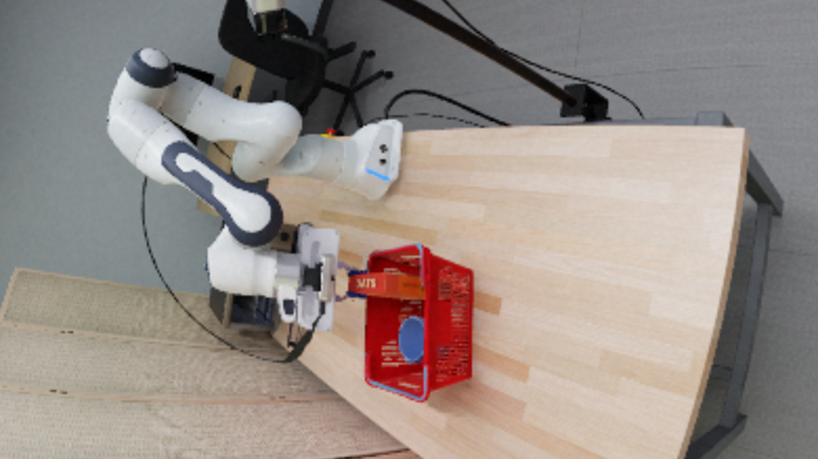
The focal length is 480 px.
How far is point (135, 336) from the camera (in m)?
1.285
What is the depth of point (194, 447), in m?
0.801
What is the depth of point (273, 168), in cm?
106.0
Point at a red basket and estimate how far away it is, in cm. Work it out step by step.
Pixel: (435, 313)
Edge pixels: (419, 243), (419, 402)
Span in pixels = 402 - 243 = 159 px
Actual span ≈ 29.3 cm
Distance from the camera = focal length * actual span / span in pixels = 480 * 29.3 / 159 = 88.5 cm
